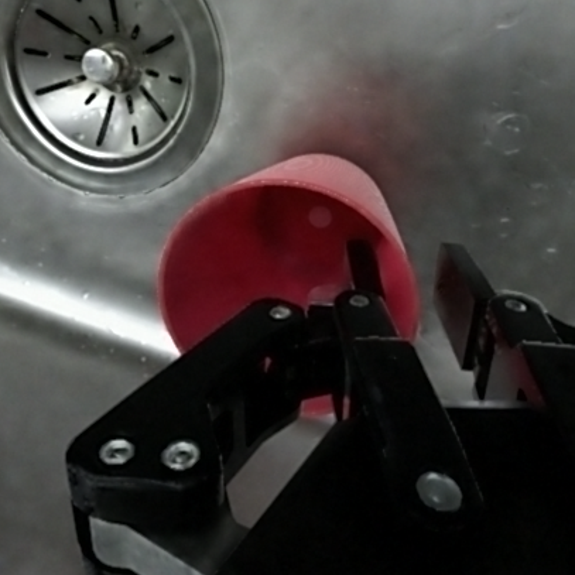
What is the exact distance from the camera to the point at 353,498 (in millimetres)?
81

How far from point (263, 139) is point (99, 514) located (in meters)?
0.171

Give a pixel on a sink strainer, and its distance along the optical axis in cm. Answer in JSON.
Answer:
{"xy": [120, 50], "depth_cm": 23.9}

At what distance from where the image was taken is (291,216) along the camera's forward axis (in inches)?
9.22

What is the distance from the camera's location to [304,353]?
0.398ft

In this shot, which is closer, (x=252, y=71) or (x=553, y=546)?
(x=553, y=546)

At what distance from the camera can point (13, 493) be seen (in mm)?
195

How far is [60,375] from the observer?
0.244 metres

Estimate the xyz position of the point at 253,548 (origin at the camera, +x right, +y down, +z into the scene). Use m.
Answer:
(-0.004, 0.033, 0.073)

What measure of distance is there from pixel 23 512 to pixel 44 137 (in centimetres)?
15.6

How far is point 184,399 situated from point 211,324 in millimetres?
95

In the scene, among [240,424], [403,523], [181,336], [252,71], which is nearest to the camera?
[403,523]

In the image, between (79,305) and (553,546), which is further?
(79,305)

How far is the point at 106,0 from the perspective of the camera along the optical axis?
22.3cm

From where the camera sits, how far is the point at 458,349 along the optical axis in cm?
14.7

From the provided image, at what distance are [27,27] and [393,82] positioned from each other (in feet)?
0.530

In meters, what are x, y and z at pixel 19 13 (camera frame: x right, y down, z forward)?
(-0.117, -0.120, 0.224)

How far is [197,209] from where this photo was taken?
149 mm
